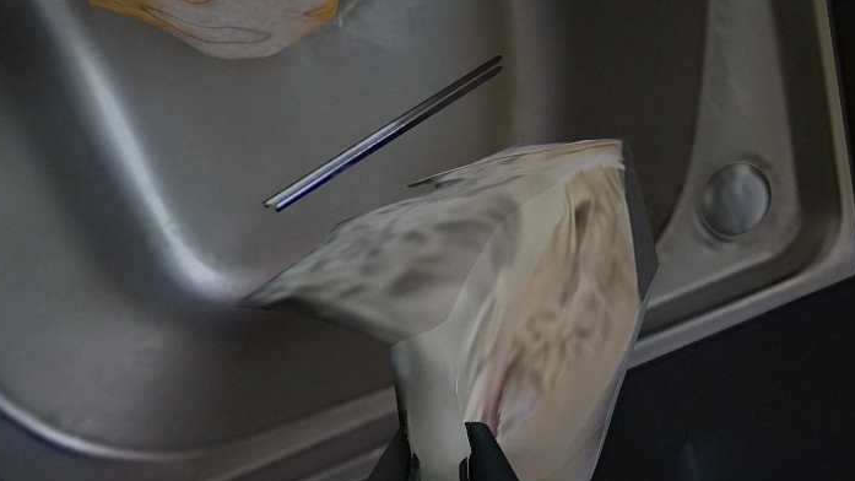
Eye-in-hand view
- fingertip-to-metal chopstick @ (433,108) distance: 32.1 centimeters
